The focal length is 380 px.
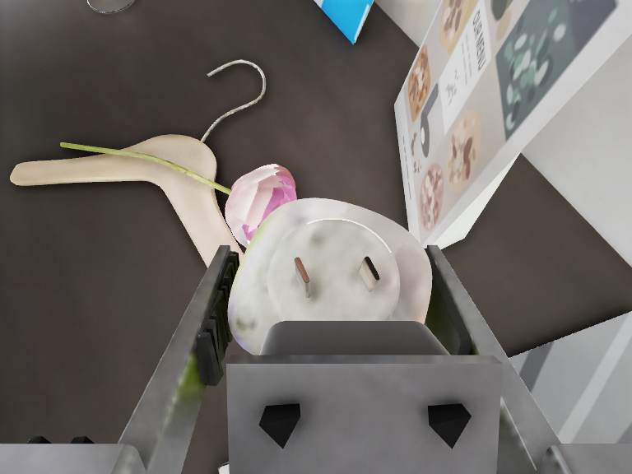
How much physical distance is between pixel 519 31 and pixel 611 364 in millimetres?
218

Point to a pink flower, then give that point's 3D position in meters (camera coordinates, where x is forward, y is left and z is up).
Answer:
(267, 180), at (0.245, 0.032, 0.036)

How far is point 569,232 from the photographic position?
282 millimetres

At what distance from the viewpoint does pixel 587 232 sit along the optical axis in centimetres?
28.2

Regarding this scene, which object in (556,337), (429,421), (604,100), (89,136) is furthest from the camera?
(89,136)

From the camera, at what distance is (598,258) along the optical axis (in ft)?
0.903

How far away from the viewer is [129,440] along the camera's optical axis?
7.7 cm

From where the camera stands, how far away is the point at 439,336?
11.9 cm

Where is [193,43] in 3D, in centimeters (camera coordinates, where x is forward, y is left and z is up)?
(34.7, 11.1, 17.7)

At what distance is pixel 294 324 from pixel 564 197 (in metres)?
0.311

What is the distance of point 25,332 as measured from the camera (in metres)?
0.259

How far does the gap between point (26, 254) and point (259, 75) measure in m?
0.231

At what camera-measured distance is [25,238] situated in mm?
282

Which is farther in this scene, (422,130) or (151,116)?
(151,116)

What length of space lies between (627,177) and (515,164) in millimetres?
74

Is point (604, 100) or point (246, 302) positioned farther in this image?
point (604, 100)

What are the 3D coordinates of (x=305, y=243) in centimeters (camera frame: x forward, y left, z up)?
(10.6, 0.3, -0.2)

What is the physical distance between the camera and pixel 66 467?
6.4 centimetres
